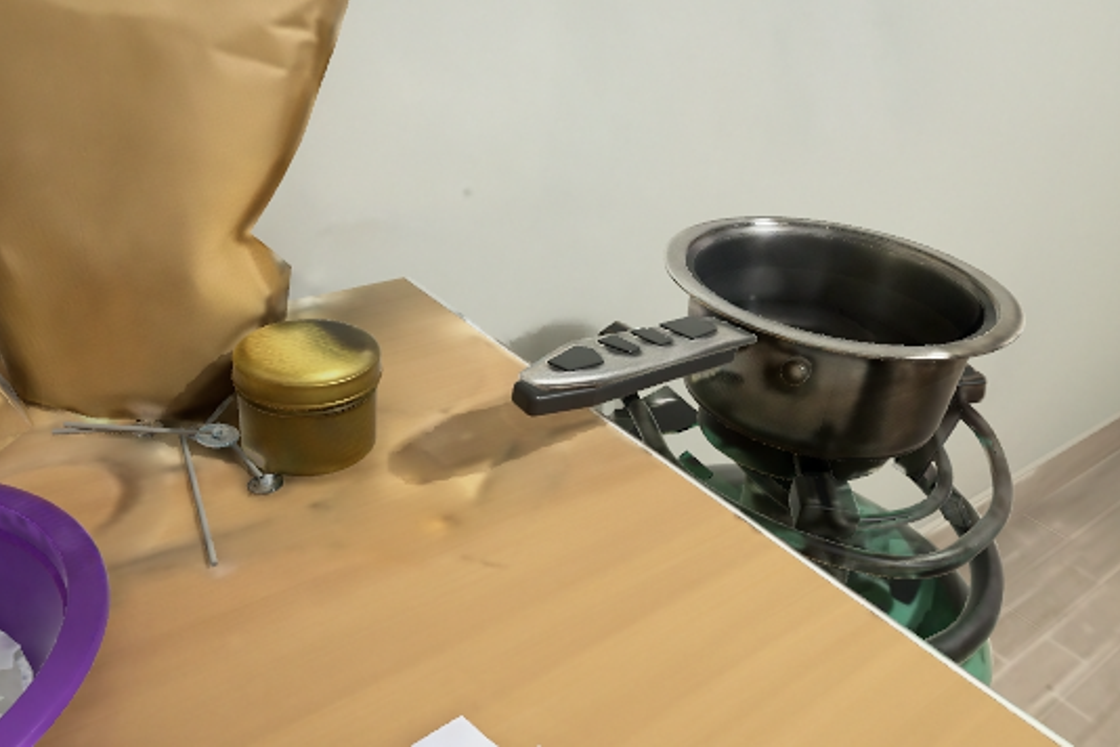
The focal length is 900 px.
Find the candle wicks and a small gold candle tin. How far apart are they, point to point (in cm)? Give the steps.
Candle wicks: at (227, 437), depth ≈ 43.1 cm
Small gold candle tin: at (330, 435), depth ≈ 40.9 cm
Difference in the image plane ≈ 5.3 cm
Depth difference = 43.1 - 40.9 = 2.2 cm
Straight-line distance = √(difference in the image plane² + depth difference²) = √(5.3² + 2.2²) = 5.7 cm
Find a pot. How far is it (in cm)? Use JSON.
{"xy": [806, 366], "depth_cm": 47.9}
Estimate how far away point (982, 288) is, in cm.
56.0
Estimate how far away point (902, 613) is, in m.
0.600
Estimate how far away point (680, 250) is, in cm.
57.4
